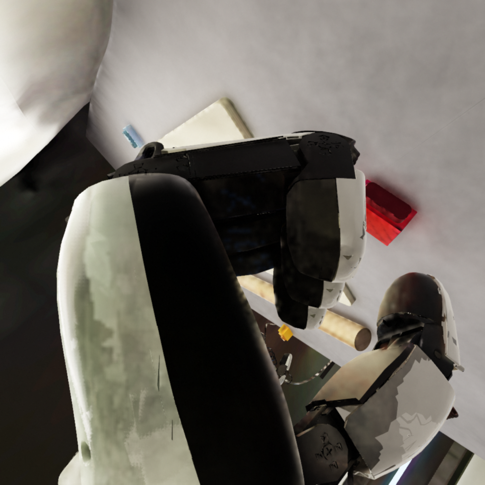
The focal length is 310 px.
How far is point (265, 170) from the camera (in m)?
0.088
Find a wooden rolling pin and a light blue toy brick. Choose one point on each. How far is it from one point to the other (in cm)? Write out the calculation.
Wooden rolling pin: at (358, 336), depth: about 32.9 cm
Light blue toy brick: at (137, 141), depth: about 44.7 cm
Gap in the image plane: about 36.7 cm
Depth gap = 44.7 - 32.9 = 11.8 cm
Total distance = sqrt(gap in the image plane^2 + depth gap^2) = sqrt(36.7^2 + 11.8^2) = 38.6 cm
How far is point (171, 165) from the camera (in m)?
0.092
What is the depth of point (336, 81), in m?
0.145
